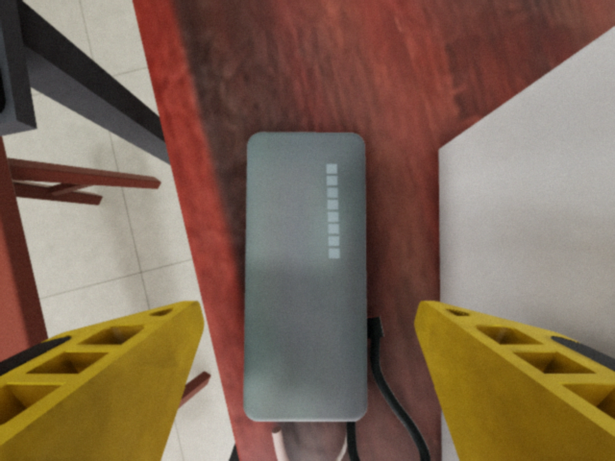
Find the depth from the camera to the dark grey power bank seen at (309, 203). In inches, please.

5.4

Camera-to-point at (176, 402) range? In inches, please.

3.1

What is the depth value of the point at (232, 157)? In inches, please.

6.4

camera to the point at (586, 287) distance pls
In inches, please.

3.0

